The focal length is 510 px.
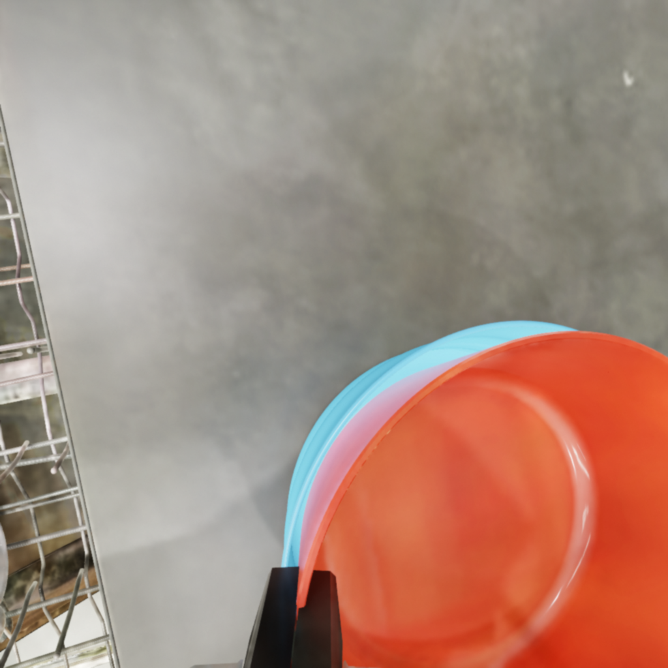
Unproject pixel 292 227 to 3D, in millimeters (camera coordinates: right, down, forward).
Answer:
(-13, -32, 157)

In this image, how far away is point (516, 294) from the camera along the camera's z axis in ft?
0.595

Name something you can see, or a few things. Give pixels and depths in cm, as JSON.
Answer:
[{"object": "dishwasher dish rack", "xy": [35, 370], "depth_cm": 38.9}]

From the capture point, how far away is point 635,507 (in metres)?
0.153

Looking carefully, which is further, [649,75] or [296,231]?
[649,75]

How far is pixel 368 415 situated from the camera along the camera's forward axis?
12.1 centimetres

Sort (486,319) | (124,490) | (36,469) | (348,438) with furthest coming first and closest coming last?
1. (36,469)
2. (486,319)
3. (124,490)
4. (348,438)

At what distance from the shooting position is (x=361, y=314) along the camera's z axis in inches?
6.50

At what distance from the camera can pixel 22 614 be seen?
0.341 meters

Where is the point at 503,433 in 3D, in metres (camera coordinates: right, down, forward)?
(0.052, 0.030, 0.157)

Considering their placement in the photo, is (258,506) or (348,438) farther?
(258,506)

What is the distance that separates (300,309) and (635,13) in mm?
167

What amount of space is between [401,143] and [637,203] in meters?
0.098

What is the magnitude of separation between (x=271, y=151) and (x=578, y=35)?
4.77 inches

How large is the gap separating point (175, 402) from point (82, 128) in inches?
3.13

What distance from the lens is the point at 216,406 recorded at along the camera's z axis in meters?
0.153

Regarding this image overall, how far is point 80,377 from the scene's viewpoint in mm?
142

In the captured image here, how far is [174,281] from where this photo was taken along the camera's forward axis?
148 mm
